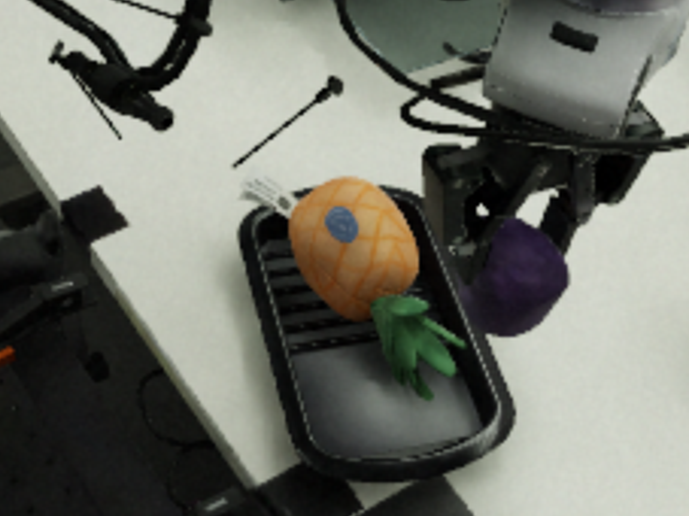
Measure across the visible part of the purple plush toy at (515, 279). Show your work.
Physical size ≈ 6.7 cm
Edge pixels: (478, 327), (549, 238)
Size in pixels = √((549 - 478)² + (327 - 238)²) = 114 px
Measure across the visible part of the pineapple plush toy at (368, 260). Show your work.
Physical size ≈ 8.0 cm
Edge pixels: (322, 299), (409, 226)
Size in pixels = √((409 - 322)² + (299 - 226)²) = 114 px
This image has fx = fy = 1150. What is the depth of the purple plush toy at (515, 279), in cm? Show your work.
Depth = focal length × physical size / size in pixels = 1150 × 6.7 / 114 = 67.6 cm
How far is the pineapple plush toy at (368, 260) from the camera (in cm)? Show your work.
Depth = focal length × physical size / size in pixels = 1150 × 8.0 / 114 = 80.7 cm
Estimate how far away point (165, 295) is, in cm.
83.8
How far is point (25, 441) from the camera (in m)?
0.78
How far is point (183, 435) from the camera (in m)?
1.63
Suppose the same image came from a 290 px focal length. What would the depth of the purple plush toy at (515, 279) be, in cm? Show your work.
Depth = focal length × physical size / size in pixels = 290 × 6.7 / 114 = 17.0 cm
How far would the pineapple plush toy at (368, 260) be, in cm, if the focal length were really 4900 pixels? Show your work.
Depth = focal length × physical size / size in pixels = 4900 × 8.0 / 114 = 343.9 cm
